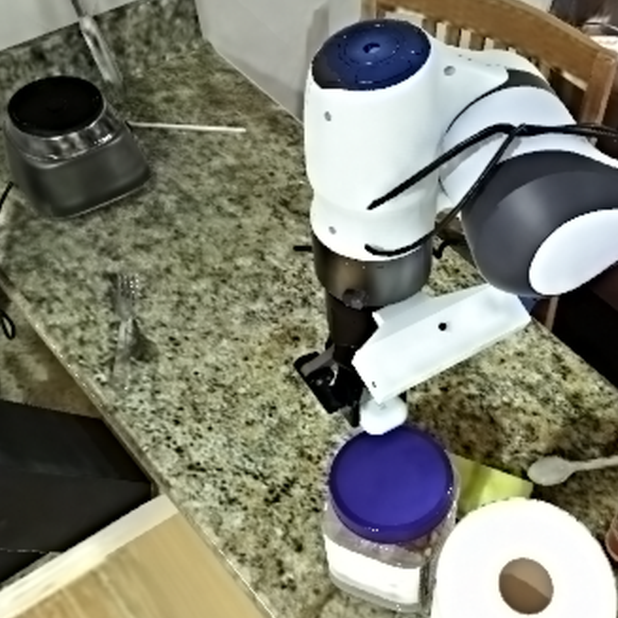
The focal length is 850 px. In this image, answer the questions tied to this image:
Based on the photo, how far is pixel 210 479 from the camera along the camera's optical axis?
3.199 feet

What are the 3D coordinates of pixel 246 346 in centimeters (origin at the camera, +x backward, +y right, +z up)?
(-109.7, -7.6, -4.9)

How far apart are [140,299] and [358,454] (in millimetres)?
483

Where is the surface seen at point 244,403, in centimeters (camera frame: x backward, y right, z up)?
(-104.0, -7.5, -11.4)

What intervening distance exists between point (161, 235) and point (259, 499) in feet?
1.46

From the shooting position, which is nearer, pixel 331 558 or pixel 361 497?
pixel 361 497

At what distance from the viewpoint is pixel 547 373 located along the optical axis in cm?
103.1

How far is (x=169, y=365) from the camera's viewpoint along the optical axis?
1087mm

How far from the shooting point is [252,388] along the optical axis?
1053 millimetres

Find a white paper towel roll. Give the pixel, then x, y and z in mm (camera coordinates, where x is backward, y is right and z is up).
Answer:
(560,594), at (-565, 176, -201)

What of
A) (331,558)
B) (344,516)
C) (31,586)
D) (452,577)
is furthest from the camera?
(31,586)

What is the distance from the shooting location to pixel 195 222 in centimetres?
125.0

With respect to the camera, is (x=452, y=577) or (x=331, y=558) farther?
(x=331, y=558)

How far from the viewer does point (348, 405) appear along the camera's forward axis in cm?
73.0

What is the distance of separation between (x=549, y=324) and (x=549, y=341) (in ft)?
2.41

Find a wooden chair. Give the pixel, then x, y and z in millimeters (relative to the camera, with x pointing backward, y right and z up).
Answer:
(458,10), at (-1494, 257, 504)

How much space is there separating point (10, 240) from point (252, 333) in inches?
14.61

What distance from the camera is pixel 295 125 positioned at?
4.517 feet

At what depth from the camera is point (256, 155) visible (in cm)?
133.5

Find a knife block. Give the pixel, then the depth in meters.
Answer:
(23, 467), 0.916 meters
